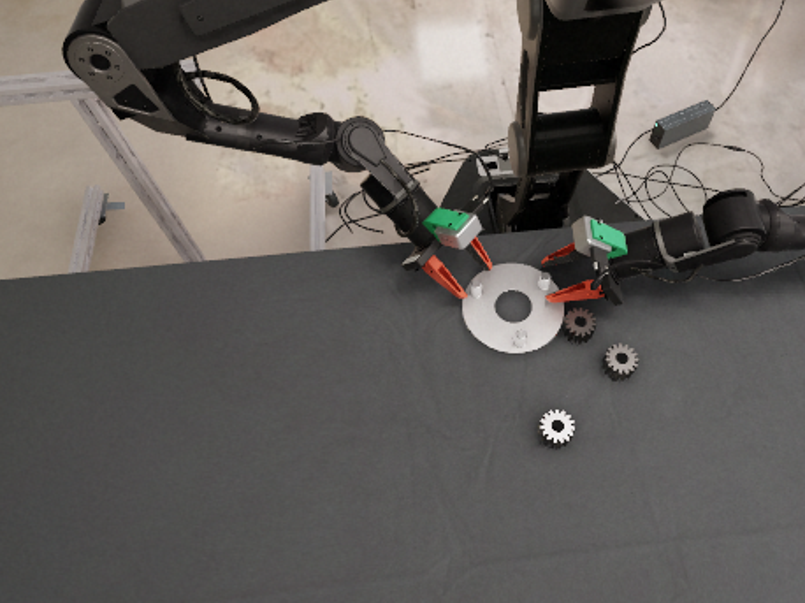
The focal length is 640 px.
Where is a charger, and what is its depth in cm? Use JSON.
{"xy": [686, 125], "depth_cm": 217.0}
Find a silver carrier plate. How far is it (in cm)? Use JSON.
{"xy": [493, 329], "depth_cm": 84.6}
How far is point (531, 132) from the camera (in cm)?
113.1
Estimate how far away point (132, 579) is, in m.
0.708
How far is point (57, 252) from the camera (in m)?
2.032
